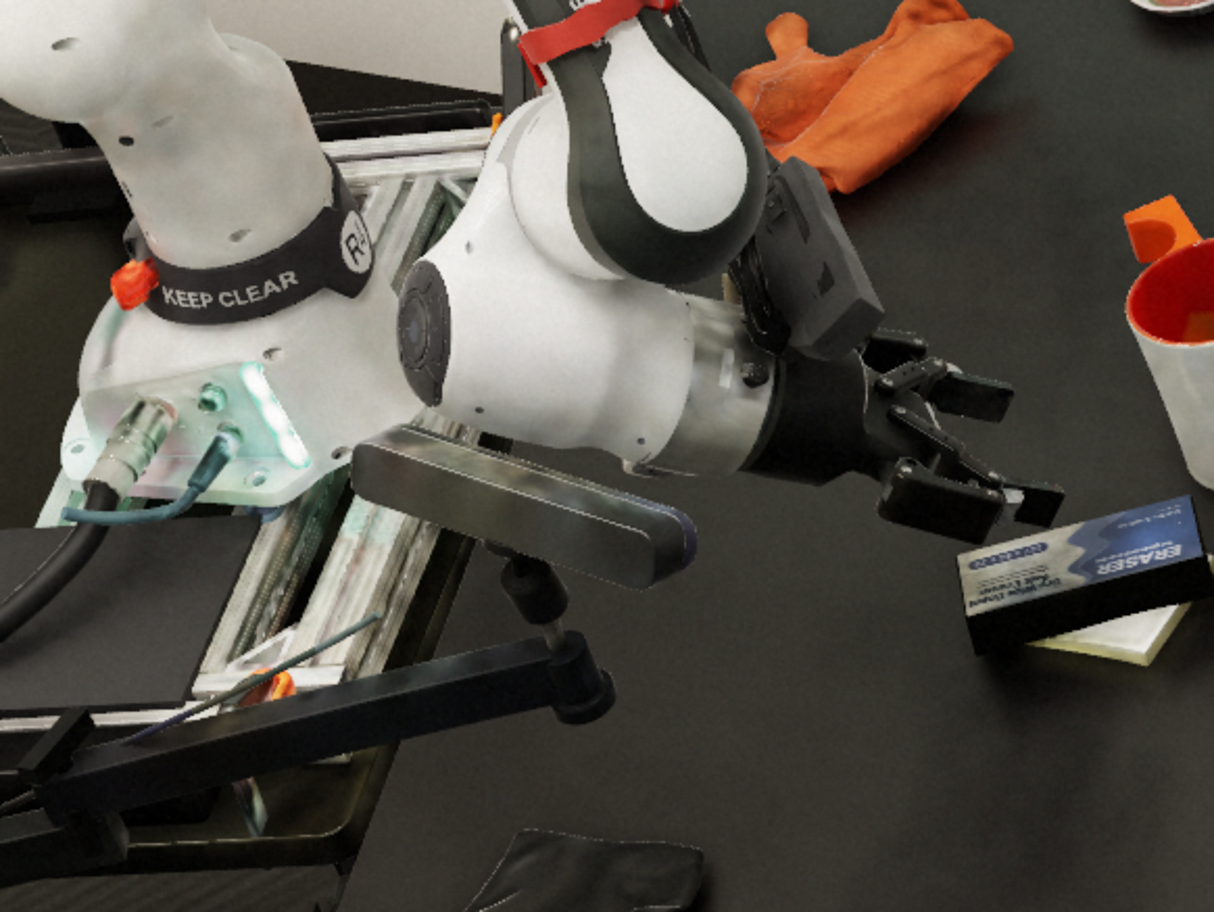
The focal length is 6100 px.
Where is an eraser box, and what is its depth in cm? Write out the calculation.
Location: (1025, 585)
Opposite edges: (964, 606), (1205, 544)
Size in pixels = √((1205 − 964)² + (606 − 544)²) = 249 px
Actual size ≈ 12.7 cm
Depth = focal length × actual size / size in pixels = 6100 × 12.7 / 249 = 311.1 cm
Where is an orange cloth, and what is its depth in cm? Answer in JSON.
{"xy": [793, 101], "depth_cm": 353.6}
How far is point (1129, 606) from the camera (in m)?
3.120
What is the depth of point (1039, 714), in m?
3.098
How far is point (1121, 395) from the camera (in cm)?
328.6
